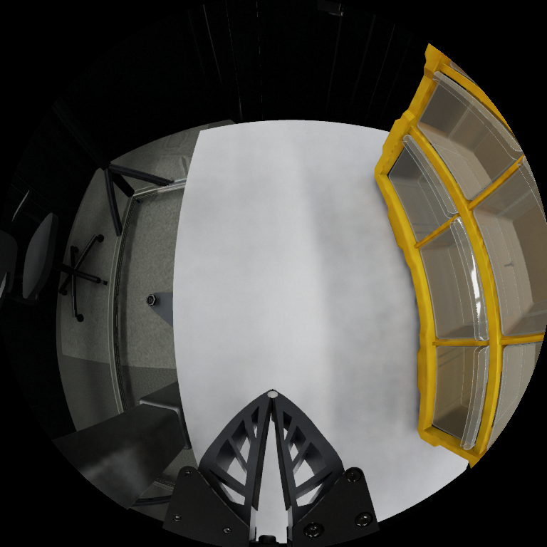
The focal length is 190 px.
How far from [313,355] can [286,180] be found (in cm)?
22.5

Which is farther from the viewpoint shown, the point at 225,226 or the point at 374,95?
the point at 374,95

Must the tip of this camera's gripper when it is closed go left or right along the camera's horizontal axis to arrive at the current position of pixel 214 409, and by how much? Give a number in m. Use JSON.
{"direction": "left", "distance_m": 0.065}

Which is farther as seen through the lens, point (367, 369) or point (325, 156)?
point (325, 156)

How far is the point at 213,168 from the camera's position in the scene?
256 mm

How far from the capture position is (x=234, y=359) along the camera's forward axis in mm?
184

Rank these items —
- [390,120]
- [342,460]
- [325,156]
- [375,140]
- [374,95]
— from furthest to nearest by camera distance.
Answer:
1. [390,120]
2. [374,95]
3. [375,140]
4. [325,156]
5. [342,460]

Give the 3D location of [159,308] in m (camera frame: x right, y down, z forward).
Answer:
(-0.617, 0.188, 0.904)

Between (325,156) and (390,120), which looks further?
(390,120)

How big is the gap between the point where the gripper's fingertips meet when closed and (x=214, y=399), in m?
0.116

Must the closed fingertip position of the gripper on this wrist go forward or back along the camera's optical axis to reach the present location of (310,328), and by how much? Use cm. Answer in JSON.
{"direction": "forward", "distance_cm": 9.9}

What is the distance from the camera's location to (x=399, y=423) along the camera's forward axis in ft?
0.503

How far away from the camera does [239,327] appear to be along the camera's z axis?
194 millimetres

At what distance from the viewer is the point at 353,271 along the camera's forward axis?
20.9 centimetres

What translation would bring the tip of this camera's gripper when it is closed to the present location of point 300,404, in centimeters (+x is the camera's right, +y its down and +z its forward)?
(3.0, 6.0, 7.6)

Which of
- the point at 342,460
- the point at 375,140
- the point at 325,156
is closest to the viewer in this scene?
the point at 342,460

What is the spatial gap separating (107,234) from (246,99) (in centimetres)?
150.3

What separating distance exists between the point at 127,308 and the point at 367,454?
4.292 feet

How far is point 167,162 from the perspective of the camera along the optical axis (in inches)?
49.87

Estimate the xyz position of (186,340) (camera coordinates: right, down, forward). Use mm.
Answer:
(-97, 74, 189)

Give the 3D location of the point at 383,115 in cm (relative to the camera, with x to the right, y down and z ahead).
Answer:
(82.2, -118.4, 91.1)

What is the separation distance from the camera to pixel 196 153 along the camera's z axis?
0.270m

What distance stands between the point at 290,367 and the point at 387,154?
290 millimetres

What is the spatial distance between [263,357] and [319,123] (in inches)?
16.27

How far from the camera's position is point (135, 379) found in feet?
2.698

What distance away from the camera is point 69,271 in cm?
82.0

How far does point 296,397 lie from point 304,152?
338 mm
